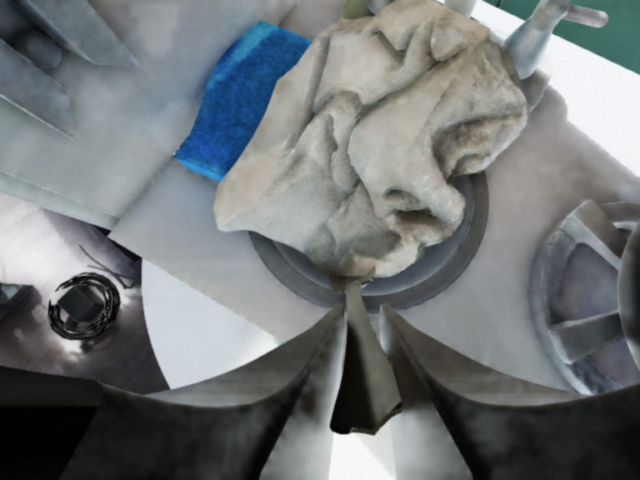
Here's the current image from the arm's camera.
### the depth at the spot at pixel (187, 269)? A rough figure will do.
8 in

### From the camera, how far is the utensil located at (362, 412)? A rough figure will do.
3 in

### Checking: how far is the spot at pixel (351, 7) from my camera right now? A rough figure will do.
8 in

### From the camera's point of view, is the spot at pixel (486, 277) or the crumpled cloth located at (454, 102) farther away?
the spot at pixel (486, 277)

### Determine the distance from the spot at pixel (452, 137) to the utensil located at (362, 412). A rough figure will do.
6 in

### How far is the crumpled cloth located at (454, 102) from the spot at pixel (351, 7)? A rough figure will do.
5 in

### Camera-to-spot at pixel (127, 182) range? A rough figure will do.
8 in

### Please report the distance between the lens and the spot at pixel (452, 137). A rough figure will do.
6 in

